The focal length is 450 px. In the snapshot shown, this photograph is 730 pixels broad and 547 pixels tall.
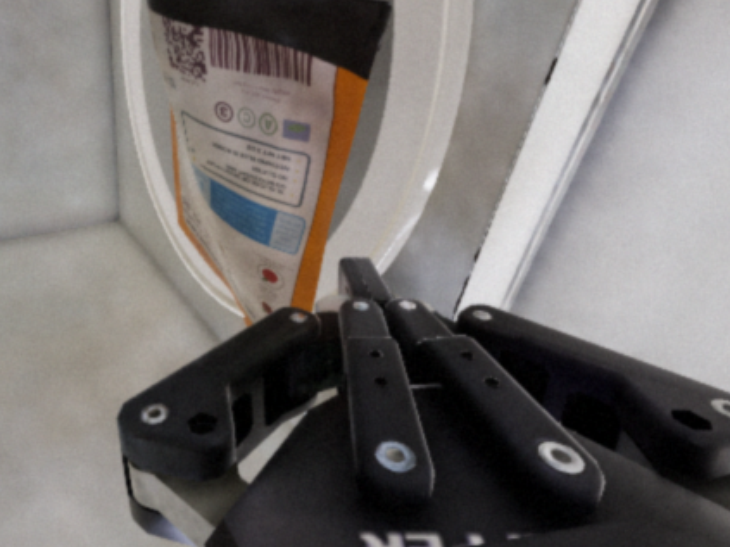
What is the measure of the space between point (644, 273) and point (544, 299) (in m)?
0.034

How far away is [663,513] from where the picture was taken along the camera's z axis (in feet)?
0.275

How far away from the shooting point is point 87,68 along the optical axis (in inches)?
12.04

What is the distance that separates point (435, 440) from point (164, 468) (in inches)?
1.97

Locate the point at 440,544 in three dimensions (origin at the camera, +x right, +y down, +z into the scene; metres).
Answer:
(0.009, 0.038, 0.070)

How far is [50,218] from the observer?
34.0cm

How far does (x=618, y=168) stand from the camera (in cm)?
17.1

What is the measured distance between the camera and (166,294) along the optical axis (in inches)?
12.46

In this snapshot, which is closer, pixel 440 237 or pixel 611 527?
pixel 611 527

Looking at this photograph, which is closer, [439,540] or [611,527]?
[611,527]

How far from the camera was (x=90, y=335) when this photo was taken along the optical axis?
0.859ft

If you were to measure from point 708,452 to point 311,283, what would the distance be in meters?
0.123

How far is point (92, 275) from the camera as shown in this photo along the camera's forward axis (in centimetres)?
31.1

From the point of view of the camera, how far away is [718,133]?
153 mm

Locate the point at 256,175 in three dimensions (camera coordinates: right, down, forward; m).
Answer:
(-0.044, -0.039, 0.165)

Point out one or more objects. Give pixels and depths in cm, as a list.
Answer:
- orange packet (290,109): 14.4 cm

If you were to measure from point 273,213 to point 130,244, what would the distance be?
254 mm

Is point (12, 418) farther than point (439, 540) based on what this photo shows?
Yes
